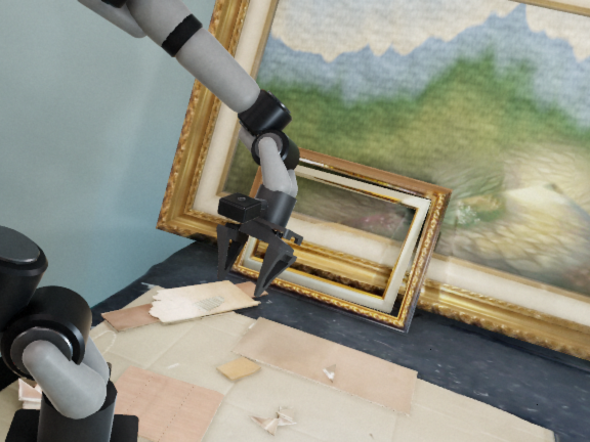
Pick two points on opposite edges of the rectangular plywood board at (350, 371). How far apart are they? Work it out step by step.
Actual size ≈ 28.3 cm
Edge pixels: (245, 333), (413, 394)
Size in pixels = √((413 − 245)² + (394 − 333)²) = 179 px
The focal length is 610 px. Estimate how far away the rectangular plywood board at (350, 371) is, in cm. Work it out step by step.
Distance from the camera = focal length × actual size / size in pixels = 610 × 28.3 / 179 = 96.4 cm
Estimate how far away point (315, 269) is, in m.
1.241
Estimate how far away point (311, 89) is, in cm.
122.7
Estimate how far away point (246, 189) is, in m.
1.294
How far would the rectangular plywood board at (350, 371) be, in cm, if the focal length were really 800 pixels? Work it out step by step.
Distance from the camera = focal length × actual size / size in pixels = 800 × 28.3 / 179 = 126.5 cm
